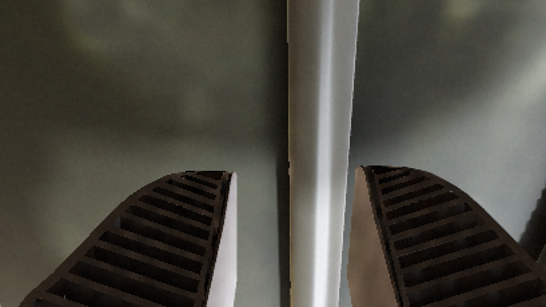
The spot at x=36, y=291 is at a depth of 10 cm.
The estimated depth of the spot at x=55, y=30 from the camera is 18 cm.
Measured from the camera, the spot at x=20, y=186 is 23 cm away.
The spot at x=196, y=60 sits 18 cm from the camera.
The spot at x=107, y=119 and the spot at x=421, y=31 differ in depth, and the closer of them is the spot at x=421, y=31.
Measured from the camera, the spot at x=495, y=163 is 19 cm away.
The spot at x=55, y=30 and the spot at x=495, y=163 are 10 cm apart.
